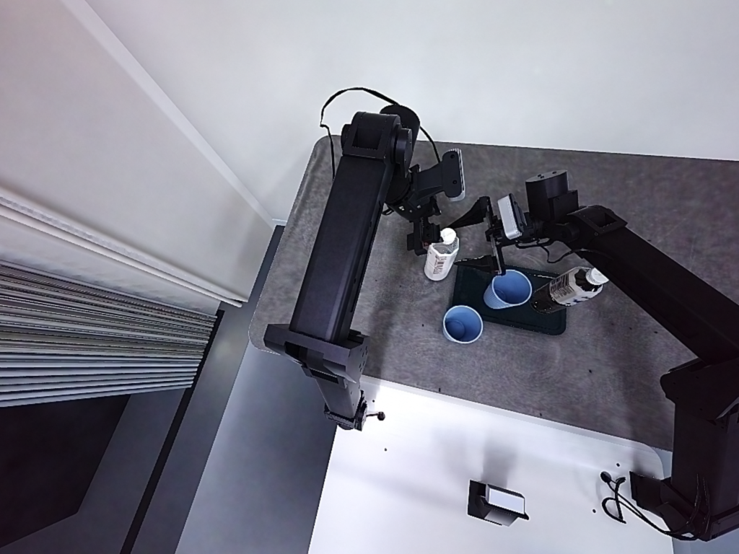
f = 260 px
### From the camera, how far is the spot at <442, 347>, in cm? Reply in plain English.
From the lens, the spot at <442, 347> is about 64 cm away.

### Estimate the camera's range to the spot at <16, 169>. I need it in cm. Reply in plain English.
The z-distance from the camera to the spot at <16, 169> is 63 cm.

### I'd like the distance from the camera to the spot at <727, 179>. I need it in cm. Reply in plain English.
From the viewpoint of this photo, the spot at <727, 179> is 69 cm away.

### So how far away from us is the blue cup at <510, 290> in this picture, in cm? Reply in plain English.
The blue cup at <510, 290> appears at a camera distance of 63 cm.

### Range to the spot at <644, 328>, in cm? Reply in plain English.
The spot at <644, 328> has a depth from the camera of 60 cm.

